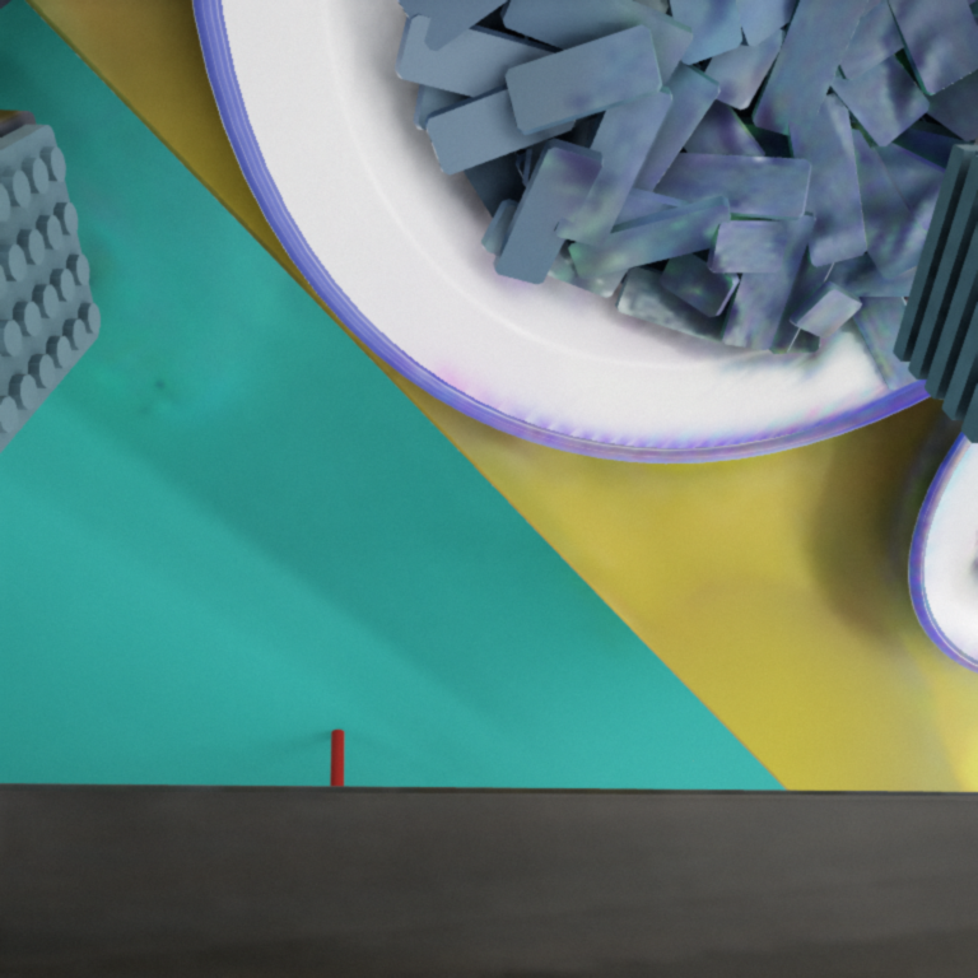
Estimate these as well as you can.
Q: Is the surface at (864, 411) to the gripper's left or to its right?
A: Confirmed: right.
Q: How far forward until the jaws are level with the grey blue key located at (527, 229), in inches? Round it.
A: 3in along the approach axis.
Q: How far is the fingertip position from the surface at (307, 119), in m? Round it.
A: 0.08m.
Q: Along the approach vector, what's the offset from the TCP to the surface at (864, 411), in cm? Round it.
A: 10cm.
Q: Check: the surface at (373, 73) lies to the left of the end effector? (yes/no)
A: Yes
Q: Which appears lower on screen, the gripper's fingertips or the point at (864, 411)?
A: In the frame, the point at (864, 411) appears lower than the gripper's fingertips.
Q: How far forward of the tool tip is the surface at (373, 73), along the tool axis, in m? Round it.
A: 0.09m more.
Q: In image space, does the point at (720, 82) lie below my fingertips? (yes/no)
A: No.
